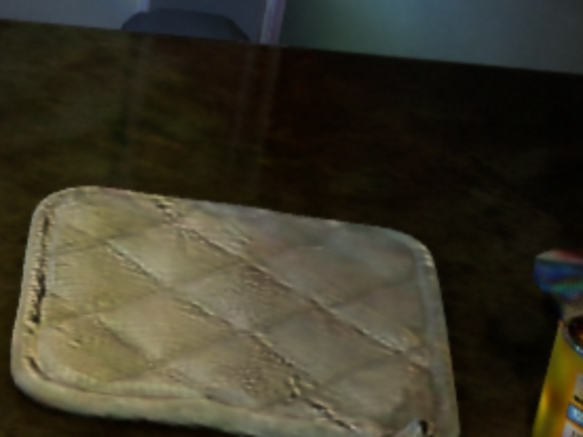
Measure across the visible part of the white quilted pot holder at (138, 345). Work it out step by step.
Actual span ≈ 19.7 cm
Edge pixels: (21, 289), (449, 355)
Span in the image = √((449 − 21)² + (355 − 289)²) = 433 px
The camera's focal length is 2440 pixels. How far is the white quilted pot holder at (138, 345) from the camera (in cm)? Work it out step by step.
Distance = focal length × actual span ÷ span in the image = 2440 × 19.7 ÷ 433 = 111.0 cm
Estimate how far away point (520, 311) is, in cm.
118.9
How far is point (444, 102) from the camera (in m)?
1.402
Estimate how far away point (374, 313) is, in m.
1.133
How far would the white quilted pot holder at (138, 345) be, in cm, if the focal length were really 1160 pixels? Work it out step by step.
Distance = focal length × actual span ÷ span in the image = 1160 × 19.7 ÷ 433 = 52.8 cm
